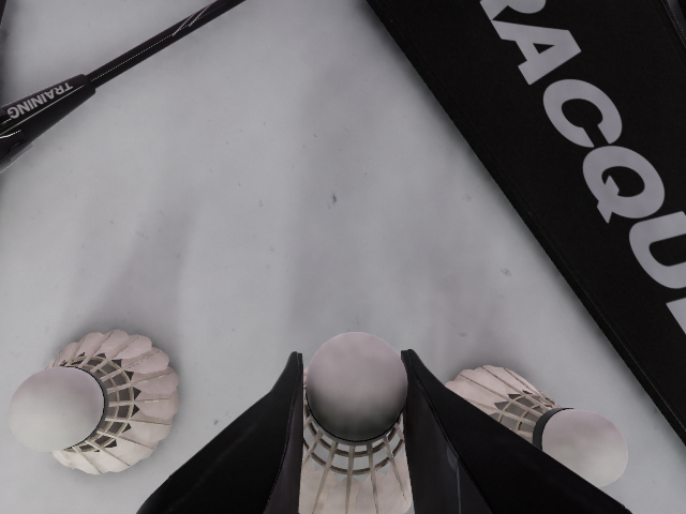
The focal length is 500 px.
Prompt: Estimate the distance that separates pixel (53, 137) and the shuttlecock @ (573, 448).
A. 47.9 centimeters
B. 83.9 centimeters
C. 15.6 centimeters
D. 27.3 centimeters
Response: D

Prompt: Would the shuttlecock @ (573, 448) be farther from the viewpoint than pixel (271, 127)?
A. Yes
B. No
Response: B

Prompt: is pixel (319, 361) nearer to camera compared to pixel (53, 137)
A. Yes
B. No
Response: A

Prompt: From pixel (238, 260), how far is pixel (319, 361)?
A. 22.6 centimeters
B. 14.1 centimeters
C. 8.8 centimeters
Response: B

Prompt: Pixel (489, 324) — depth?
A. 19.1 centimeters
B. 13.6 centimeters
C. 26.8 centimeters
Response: C

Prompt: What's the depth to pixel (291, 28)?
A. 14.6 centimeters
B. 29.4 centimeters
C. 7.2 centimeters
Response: B

